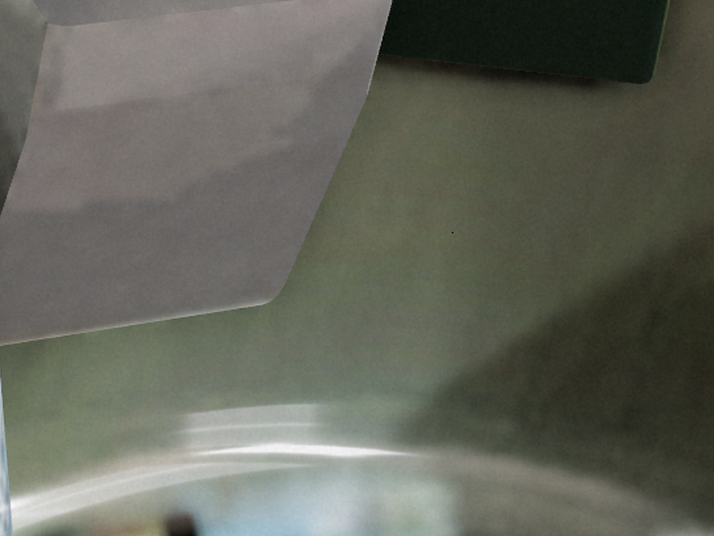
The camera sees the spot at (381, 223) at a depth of 0.421 metres.
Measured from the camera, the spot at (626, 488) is 0.437 metres away.
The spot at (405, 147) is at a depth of 0.414 metres.
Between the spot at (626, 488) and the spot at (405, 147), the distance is 0.054 metres.
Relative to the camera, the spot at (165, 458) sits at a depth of 0.435 metres.
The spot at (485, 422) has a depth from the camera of 0.438 metres.
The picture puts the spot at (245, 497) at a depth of 0.437 metres.
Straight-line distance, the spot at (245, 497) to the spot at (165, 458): 0.011 metres.
